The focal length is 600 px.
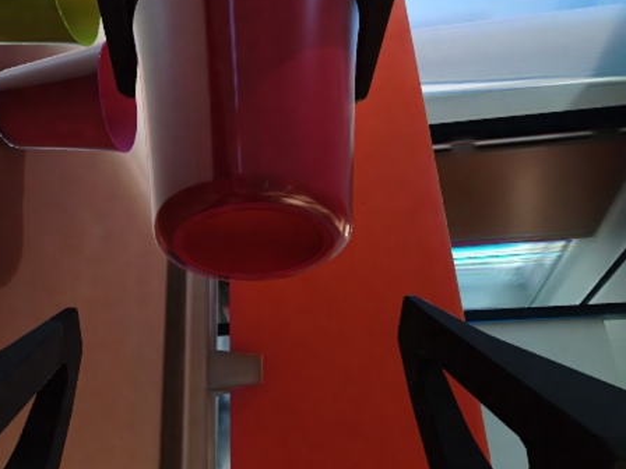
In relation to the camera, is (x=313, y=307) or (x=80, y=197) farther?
(x=313, y=307)

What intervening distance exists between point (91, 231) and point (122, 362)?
5.74 inches

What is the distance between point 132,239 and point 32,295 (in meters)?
0.238

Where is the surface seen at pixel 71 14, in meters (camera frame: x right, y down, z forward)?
(-0.153, -0.140, 0.356)

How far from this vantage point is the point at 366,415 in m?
0.761

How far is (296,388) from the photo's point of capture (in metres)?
0.776

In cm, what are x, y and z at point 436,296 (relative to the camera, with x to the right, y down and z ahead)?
(15.8, 8.0, 82.0)

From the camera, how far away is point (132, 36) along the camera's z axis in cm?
19.4

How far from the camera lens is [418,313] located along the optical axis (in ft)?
0.483

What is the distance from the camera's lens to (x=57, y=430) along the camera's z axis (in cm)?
13.2

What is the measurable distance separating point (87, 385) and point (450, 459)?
0.432 meters

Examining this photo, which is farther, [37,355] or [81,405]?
[81,405]

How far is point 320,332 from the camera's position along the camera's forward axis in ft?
2.635

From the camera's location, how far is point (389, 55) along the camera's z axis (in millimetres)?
983

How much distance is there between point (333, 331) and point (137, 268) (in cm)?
28.0

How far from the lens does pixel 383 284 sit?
828 mm

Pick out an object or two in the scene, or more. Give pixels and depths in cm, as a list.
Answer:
- crimson cup (255, 4): 16.0 cm
- magenta cup (60, 87): 35.4 cm
